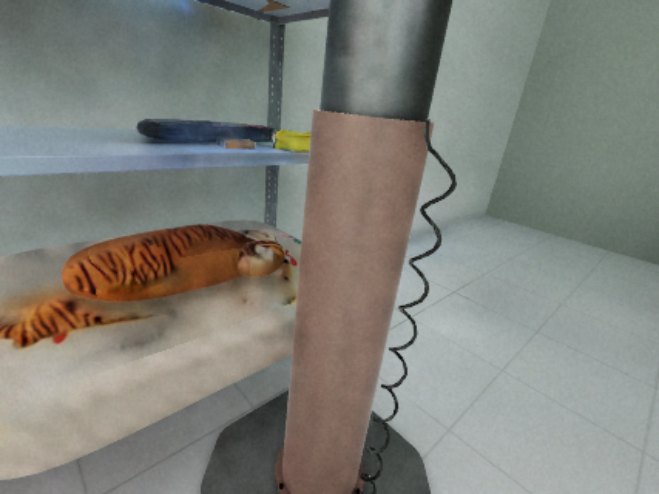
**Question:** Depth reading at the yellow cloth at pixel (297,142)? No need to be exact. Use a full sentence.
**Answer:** The estimated depth of the yellow cloth at pixel (297,142) from the camera is 90cm.

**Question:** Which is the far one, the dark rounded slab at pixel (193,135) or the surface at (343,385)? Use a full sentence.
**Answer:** When the dark rounded slab at pixel (193,135) and the surface at (343,385) are compared by camera distance, the farther is the dark rounded slab at pixel (193,135).

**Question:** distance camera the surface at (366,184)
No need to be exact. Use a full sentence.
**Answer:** The surface at (366,184) has a depth from the camera of 45cm.

